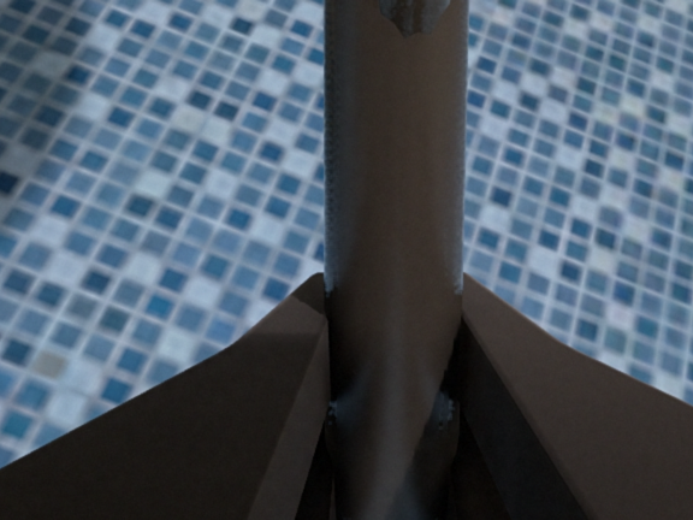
3D distance between the spot at pixel <318, 359> and the spot at pixel <330, 485> - 2.4 centimetres
lens-to-spot at pixel <332, 368> distance - 9.7 centimetres
depth at the spot at pixel <367, 1> - 7.0 centimetres
real distance the spot at pixel <295, 346> to the spot at pixel <385, 329> - 0.9 centimetres
the spot at pixel <295, 346> camera depth - 8.4 centimetres
Euclidean distance the spot at pixel <332, 368> to the spot at pixel <367, 1> - 3.9 centimetres
depth at the spot at pixel <318, 359> - 8.6 centimetres
